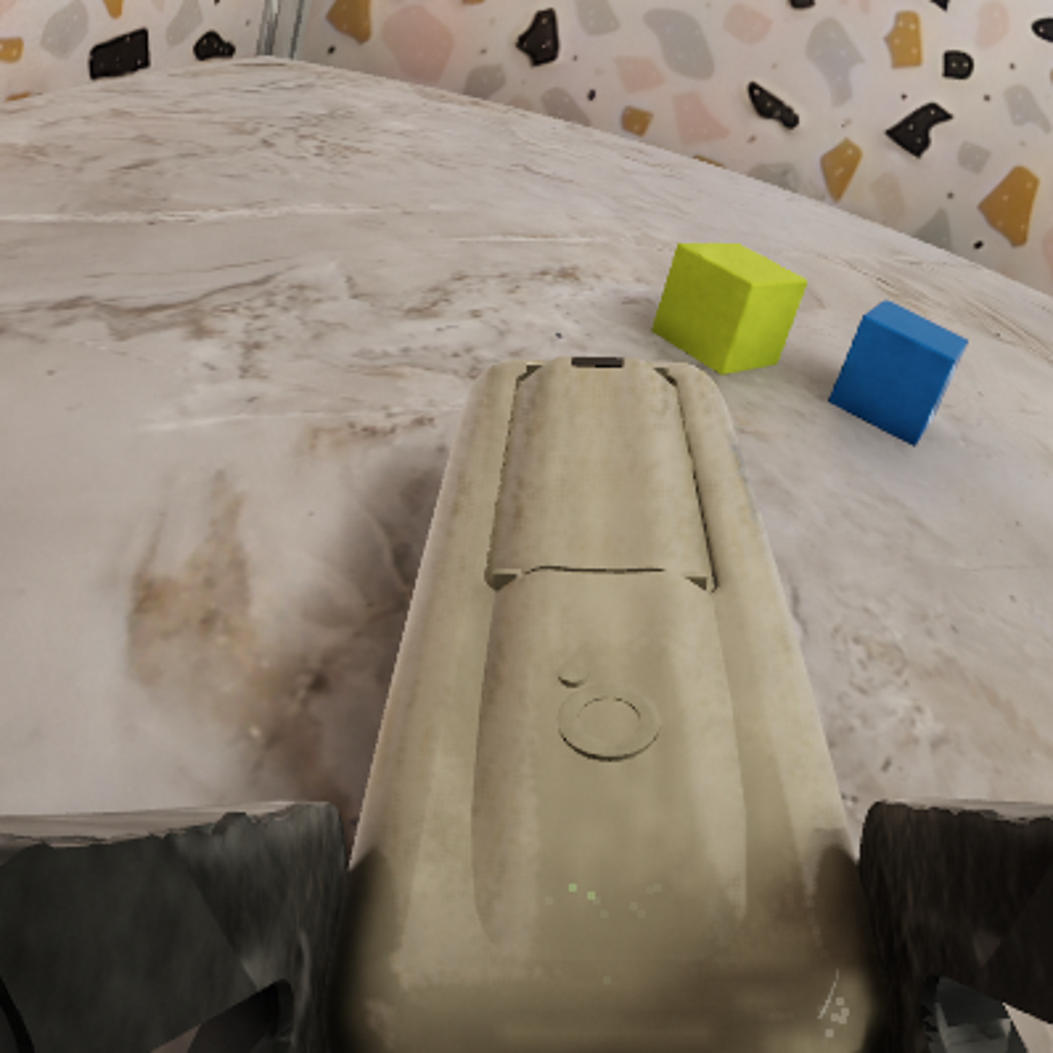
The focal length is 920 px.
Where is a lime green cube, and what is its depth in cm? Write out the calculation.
Location: (713, 297)
Edges: (664, 284), (788, 331)
Span in pixels = sqrt((788 - 664)^2 + (331 - 284)^2) = 133 px
Actual span ≈ 4.0 cm
Distance from the camera = focal length * actual span / span in pixels = 920 * 4.0 / 133 = 27.7 cm
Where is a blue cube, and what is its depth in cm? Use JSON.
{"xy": [903, 398], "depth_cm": 25.1}
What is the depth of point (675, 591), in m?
0.098
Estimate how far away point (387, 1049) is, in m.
0.061
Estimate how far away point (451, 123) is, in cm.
46.6
